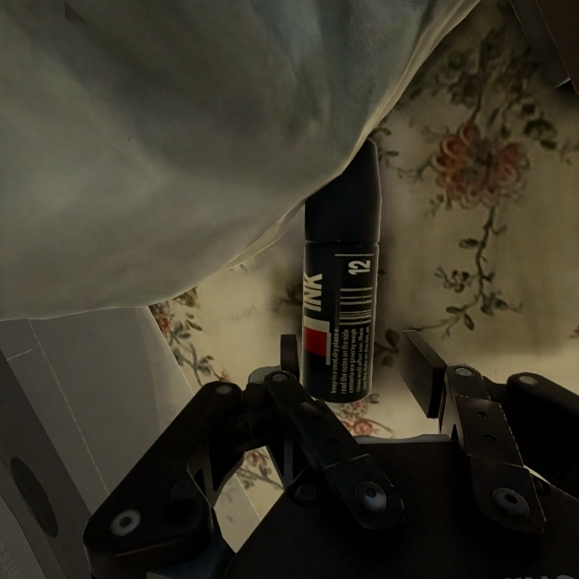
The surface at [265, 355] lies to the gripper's left.
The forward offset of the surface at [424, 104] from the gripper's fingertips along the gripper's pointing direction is 1.8 cm.
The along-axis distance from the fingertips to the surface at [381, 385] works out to 0.7 cm.
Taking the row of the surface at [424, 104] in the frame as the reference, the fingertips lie below it.
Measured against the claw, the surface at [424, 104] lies right.
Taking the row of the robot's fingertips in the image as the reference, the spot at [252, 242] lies above it.
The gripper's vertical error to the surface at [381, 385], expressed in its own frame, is 2.4 cm down.
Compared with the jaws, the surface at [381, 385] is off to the right.
